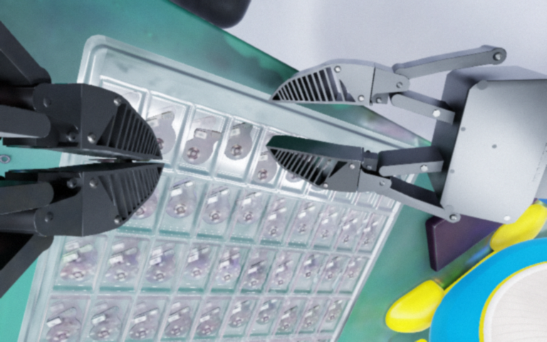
1. Aligning with the small rounded plate located at 194,152. Lateral correction? Vertical correction? Round it. Answer in a sentence.
Lining the jaws up with the small rounded plate located at 194,152 requires a translation of 1 cm to the right and 1 cm up.
2. How far does the arm still need to advance before the fingertips are even with the small rounded plate located at 194,152? Round it. Answer in a sentence.
The fingertips would draw even with the small rounded plate located at 194,152 after a forward move of 6 cm.
